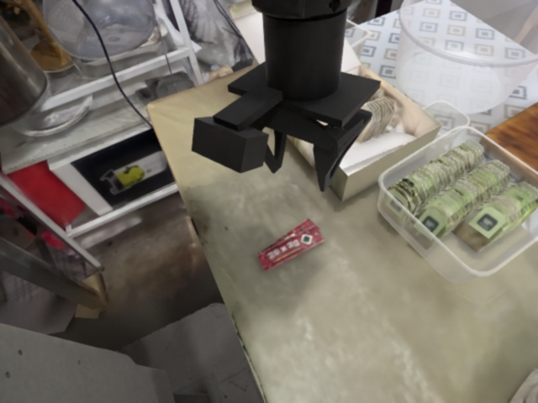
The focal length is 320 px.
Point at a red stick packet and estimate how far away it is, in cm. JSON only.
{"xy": [313, 239], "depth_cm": 42.2}
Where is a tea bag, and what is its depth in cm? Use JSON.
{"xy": [487, 227], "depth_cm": 37.5}
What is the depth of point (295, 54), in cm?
21.3
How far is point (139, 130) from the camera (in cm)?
89.7
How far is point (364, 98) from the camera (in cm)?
23.5
